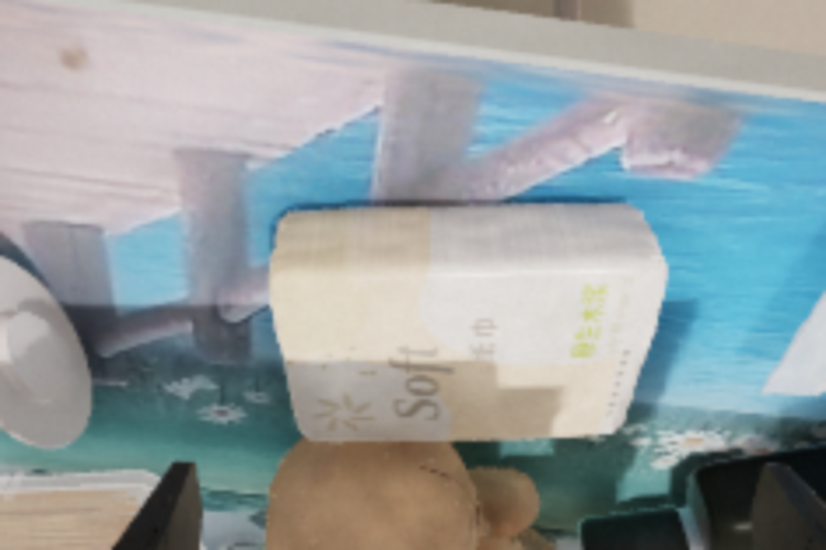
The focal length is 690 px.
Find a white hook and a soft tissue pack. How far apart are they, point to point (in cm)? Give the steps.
White hook: at (47, 383), depth ~ 13.4 cm
Soft tissue pack: at (572, 313), depth ~ 11.5 cm
Gap in the image plane ~ 9.8 cm
Depth gap = 13.4 - 11.5 = 1.9 cm
Total distance = sqrt(gap in the image plane**2 + depth gap**2) = sqrt(9.8**2 + 1.9**2) = 10.0 cm
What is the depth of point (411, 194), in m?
0.12
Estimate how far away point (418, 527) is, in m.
0.14
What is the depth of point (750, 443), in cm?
17.8
